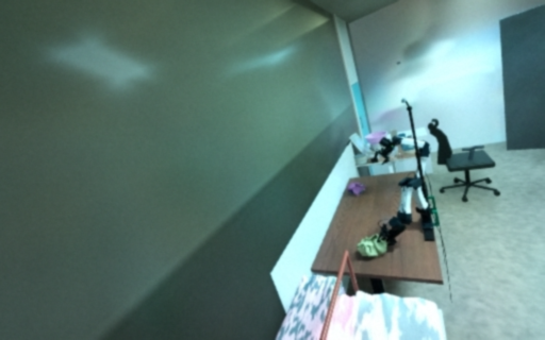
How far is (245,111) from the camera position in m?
1.346

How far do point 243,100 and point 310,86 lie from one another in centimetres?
116.9

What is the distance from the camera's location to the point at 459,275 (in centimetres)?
213.4

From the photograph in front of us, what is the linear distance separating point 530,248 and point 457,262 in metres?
0.621

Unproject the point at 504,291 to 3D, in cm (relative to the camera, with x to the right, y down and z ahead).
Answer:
(182.8, 96.2, 188.7)

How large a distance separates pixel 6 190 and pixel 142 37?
2.087 feet

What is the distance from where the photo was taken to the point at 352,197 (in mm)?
2553

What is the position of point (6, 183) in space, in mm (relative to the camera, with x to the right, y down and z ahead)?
(-597, 30, 537)

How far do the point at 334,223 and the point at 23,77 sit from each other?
6.958 feet

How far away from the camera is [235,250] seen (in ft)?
3.699

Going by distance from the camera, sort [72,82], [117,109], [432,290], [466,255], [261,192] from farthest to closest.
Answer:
1. [466,255]
2. [432,290]
3. [261,192]
4. [117,109]
5. [72,82]

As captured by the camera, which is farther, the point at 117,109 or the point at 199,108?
the point at 199,108

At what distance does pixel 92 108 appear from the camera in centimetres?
70.1

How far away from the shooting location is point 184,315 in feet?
2.822

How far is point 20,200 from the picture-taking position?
21.73 inches

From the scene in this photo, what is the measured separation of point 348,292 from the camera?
7.672 ft

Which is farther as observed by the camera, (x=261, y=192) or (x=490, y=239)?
(x=490, y=239)
